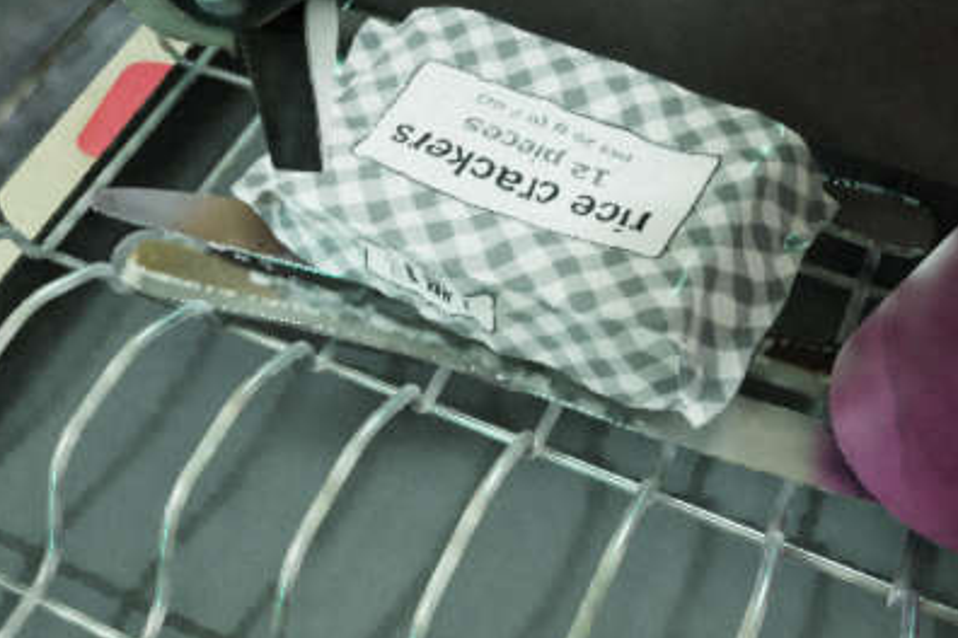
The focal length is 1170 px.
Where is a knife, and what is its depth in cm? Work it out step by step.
Pixel: (240, 283)
Edges: (114, 250), (848, 462)
Apparent span = sqrt((848 - 114)^2 + (462 - 250)^2) = 764 px
Real span ≈ 20.1 cm
Depth = focal length * real span / apparent span = 1170 * 20.1 / 764 = 30.8 cm
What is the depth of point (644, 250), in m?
0.268
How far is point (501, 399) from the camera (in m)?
0.342
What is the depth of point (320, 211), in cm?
28.8
